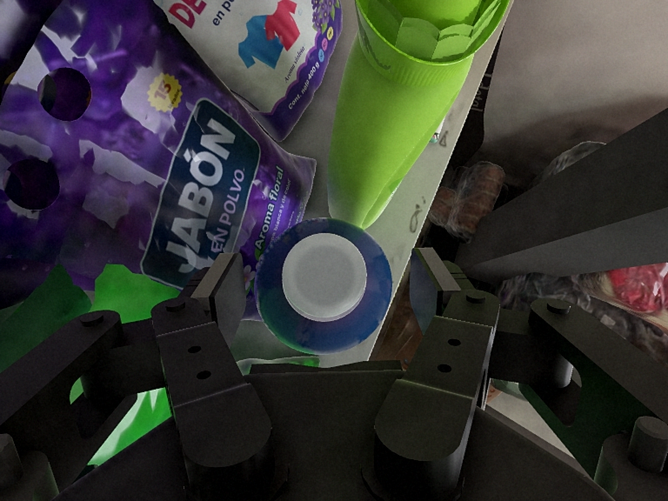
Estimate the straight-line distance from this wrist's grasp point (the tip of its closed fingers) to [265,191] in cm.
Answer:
20.2

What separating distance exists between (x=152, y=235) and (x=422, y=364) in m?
0.250

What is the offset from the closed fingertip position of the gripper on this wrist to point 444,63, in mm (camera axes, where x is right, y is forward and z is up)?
(47, 20, 85)

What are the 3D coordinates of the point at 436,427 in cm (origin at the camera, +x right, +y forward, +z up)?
(1.4, 6.0, -2.4)

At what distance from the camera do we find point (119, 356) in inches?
4.10

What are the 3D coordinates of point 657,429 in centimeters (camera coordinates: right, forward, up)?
(5.1, 6.9, -2.8)

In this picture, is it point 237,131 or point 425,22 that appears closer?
point 425,22

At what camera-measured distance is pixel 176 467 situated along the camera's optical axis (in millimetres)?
65

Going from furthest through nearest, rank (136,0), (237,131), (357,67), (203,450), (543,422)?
(543,422) > (237,131) > (136,0) > (357,67) > (203,450)

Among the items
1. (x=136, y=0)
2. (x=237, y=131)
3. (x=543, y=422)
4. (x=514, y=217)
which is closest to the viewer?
(x=136, y=0)

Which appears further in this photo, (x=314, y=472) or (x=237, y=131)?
(x=237, y=131)

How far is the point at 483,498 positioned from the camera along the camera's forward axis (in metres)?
0.059

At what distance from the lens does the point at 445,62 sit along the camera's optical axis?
0.183 m

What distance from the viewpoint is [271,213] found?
35.4cm

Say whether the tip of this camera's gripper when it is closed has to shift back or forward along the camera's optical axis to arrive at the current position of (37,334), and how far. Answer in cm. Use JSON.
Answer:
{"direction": "forward", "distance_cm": 5.4}

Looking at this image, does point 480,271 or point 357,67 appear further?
point 480,271

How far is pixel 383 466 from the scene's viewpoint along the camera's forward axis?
59mm

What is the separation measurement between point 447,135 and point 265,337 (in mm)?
275

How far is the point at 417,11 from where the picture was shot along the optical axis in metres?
0.160

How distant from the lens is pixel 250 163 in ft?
1.080

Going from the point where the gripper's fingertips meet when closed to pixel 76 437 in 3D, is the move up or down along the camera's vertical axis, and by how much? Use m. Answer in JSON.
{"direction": "down", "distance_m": 0.030}

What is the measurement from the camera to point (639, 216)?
1.716ft

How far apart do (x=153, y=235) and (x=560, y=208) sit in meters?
0.675

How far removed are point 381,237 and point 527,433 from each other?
0.629 m

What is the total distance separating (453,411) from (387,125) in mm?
174

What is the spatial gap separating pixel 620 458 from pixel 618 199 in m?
0.608

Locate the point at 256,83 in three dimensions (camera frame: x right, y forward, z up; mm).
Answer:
(-66, 371, 142)
